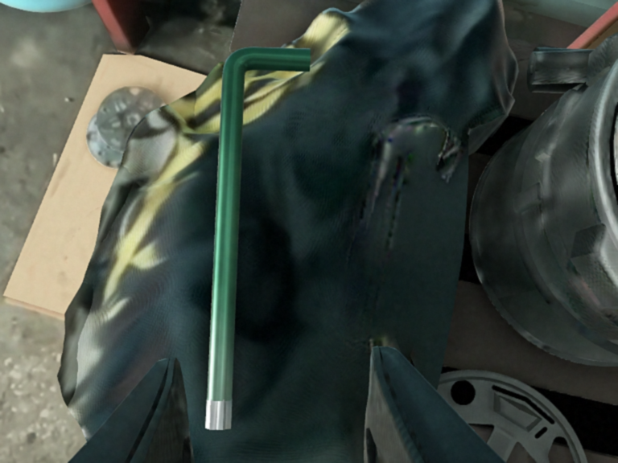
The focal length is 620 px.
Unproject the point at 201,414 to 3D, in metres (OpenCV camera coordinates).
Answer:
(-0.038, 0.065, 0.220)

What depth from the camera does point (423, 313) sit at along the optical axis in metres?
0.231

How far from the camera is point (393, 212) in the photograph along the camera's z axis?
0.223 metres

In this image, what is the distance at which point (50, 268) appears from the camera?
0.822 meters

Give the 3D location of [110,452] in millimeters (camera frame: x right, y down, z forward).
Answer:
(-22, 25, 70)

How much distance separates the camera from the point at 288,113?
9.63 inches

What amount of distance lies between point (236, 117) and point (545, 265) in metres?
0.119

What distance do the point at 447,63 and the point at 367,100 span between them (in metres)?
0.033

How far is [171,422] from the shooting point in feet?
0.275

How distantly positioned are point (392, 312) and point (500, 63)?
0.341 ft

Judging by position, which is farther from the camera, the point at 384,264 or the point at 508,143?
the point at 508,143

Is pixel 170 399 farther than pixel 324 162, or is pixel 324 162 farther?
pixel 324 162

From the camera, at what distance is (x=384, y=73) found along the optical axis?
23.1 cm

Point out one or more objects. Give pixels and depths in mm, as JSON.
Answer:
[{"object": "green hex key", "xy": [275, 55], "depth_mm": 222}, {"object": "grey round plate", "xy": [513, 419], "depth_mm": 263}]

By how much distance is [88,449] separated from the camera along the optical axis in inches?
2.79

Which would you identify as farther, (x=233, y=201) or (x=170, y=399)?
(x=233, y=201)

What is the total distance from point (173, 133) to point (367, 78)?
9.2cm

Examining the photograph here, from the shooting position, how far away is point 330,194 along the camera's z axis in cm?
22.8
